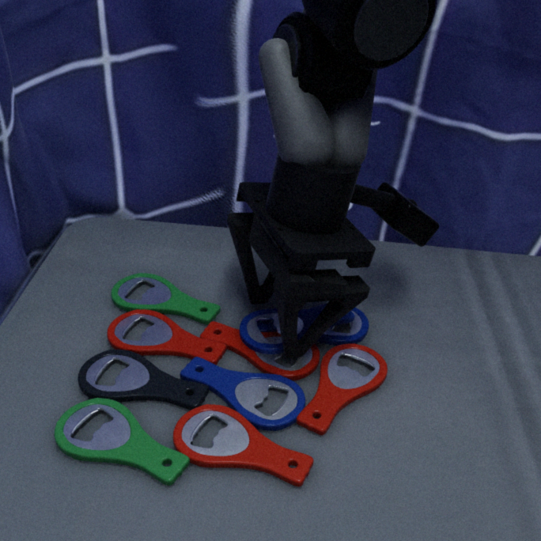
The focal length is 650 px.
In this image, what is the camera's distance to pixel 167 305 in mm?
533

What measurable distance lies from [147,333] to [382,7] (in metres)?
0.289

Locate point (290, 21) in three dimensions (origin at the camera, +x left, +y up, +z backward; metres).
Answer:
(-0.013, 0.157, -0.416)

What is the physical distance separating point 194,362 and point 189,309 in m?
0.063

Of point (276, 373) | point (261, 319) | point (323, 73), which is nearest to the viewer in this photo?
point (323, 73)

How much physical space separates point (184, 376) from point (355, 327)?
0.143m

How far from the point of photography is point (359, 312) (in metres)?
0.534

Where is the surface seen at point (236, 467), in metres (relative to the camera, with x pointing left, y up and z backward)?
(0.022, -0.125, -0.408)

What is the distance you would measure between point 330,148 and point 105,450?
239 mm

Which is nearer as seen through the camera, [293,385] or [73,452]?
[73,452]

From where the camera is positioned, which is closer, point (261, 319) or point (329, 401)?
point (329, 401)

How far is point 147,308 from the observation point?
53.0cm

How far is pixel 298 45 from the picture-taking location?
1.324 ft

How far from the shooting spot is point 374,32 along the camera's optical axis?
0.363 metres

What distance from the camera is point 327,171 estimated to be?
0.417 m

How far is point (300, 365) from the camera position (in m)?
0.480

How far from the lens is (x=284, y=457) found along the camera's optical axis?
0.409m

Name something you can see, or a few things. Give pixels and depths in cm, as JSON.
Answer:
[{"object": "red bottle opener", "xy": [245, 438], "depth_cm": 42.2}, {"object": "green bottle opener", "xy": [179, 300], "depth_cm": 53.9}, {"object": "blue bottle opener", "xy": [256, 339], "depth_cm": 49.3}, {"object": "black bottle opener", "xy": [145, 387], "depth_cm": 45.6}]
